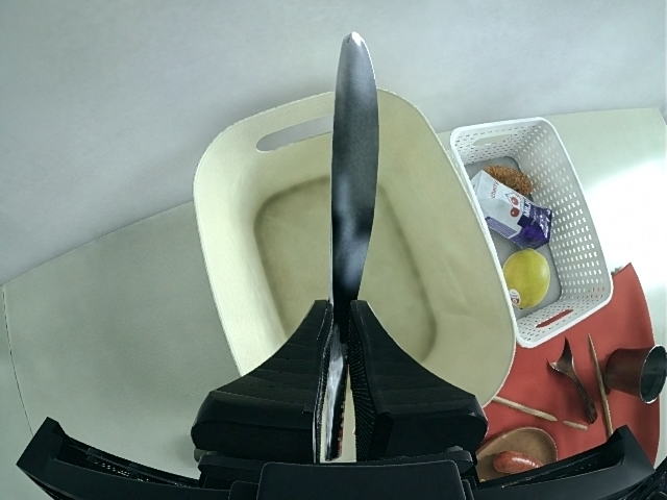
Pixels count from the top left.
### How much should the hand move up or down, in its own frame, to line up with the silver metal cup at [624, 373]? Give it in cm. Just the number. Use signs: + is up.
-17.5

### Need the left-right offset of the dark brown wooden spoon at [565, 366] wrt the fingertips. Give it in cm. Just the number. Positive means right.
+28.1

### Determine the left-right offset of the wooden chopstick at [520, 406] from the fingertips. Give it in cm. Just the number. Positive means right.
+21.6

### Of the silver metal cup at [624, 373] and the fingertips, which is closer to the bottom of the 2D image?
the silver metal cup at [624, 373]

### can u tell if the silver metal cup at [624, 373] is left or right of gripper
right

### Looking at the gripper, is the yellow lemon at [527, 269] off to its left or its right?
right

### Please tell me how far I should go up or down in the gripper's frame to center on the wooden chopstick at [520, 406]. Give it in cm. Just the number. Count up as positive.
-21.1

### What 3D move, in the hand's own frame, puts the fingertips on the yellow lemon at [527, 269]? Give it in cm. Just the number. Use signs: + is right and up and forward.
+19.3, -5.3, +15.1

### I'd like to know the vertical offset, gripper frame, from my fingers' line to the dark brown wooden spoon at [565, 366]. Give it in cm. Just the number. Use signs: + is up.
-17.4

